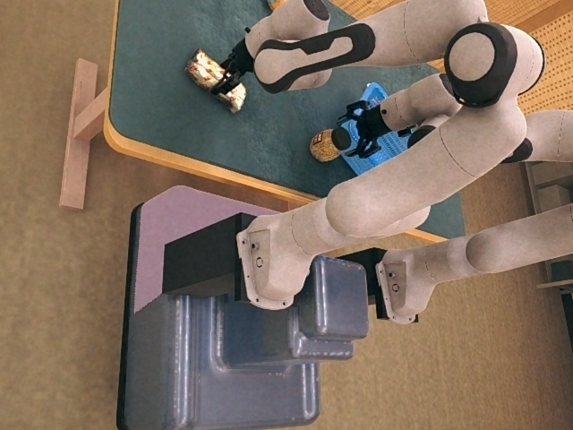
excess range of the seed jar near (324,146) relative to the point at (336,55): 504 millimeters.
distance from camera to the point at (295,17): 1014 millimeters.
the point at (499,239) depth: 1224 millimeters.
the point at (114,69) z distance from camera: 1087 millimeters.
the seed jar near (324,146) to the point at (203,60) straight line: 395 millimeters.
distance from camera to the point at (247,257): 1168 millimeters.
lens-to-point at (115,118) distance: 1058 millimeters.
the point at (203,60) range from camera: 1228 millimeters.
